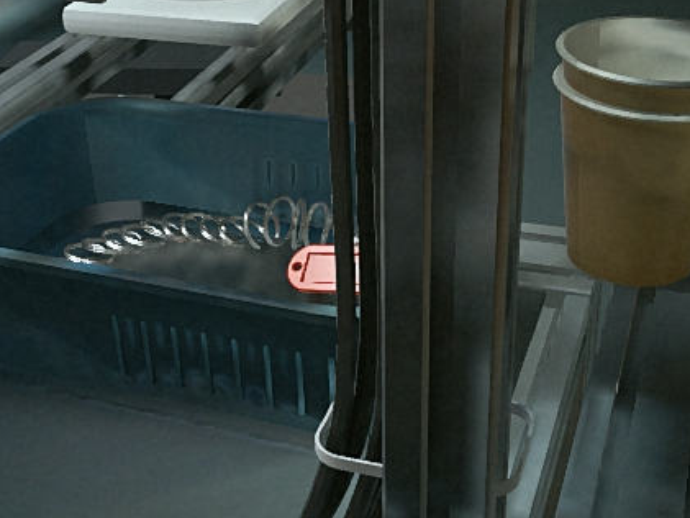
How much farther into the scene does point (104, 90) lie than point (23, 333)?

about 23.6 inches

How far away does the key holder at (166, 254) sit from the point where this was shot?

about 22.4 inches

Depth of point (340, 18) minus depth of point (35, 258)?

about -5.9 inches

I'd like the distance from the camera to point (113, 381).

about 18.8 inches

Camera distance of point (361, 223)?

about 13.2 inches

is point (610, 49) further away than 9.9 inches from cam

yes

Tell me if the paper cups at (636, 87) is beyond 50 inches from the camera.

no

